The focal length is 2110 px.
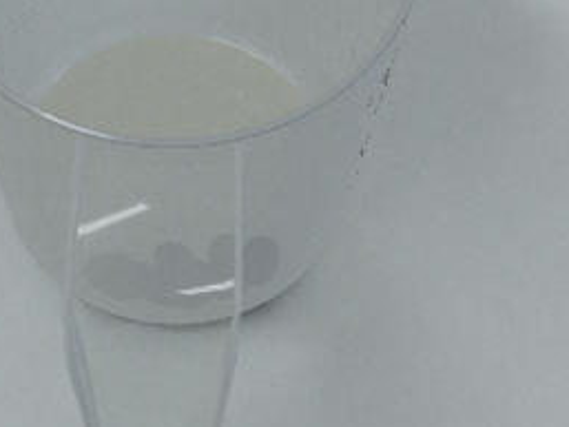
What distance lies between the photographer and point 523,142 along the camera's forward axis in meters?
0.418

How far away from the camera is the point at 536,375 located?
0.396 metres

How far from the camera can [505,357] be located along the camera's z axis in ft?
1.304

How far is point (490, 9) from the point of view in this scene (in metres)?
0.432

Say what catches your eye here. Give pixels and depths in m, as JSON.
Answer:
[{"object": "clear plastic measuring cup", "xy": [187, 36], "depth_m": 0.425}]

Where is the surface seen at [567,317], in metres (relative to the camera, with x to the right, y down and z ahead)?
(0.053, 0.020, 0.402)

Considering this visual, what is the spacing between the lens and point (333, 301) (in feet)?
1.316

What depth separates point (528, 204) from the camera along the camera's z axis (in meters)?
0.412

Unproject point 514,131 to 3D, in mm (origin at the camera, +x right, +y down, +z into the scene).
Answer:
(45, -16, 419)

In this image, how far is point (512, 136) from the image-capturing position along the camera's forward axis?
0.419 meters

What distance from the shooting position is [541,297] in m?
0.403
